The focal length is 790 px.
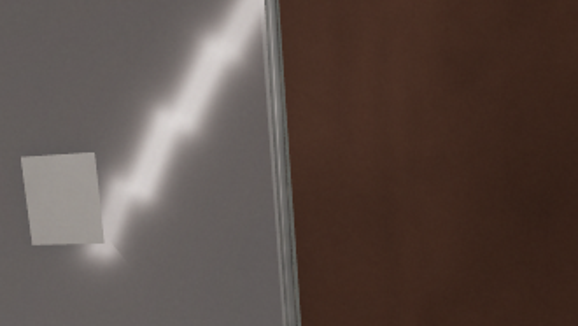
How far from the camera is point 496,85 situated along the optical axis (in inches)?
13.78

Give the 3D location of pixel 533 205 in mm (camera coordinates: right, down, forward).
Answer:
(110, 19, 359)

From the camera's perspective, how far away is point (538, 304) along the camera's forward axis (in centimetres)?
36.7

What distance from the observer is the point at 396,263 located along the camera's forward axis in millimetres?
372

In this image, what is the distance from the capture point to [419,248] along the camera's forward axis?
14.52 inches

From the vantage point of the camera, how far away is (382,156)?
0.362 metres

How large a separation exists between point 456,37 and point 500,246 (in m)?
0.097

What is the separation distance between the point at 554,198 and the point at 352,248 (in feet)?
0.305

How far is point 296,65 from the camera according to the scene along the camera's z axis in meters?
0.359

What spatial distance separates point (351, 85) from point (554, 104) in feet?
0.292

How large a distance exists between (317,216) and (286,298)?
10.2 cm

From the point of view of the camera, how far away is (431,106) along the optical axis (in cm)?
35.5

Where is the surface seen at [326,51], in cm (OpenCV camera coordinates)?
(1.7, -5.0, 35.6)

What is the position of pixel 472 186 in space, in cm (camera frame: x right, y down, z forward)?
(8.3, 1.1, 36.0)

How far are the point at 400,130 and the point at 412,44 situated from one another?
39 millimetres

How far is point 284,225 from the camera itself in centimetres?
26.8

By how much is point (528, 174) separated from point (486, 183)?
0.019m

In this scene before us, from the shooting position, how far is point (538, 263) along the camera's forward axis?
14.32 inches
